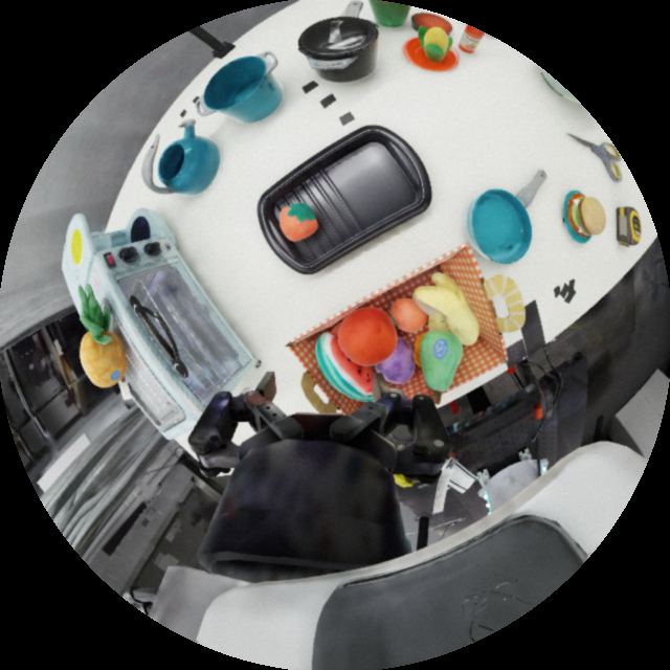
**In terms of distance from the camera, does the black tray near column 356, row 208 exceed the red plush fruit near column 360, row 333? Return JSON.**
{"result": true}

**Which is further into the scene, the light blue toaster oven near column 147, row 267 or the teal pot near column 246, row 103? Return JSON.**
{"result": "light blue toaster oven"}

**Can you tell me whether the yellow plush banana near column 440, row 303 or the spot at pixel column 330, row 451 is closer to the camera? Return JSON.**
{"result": "spot at pixel column 330, row 451"}

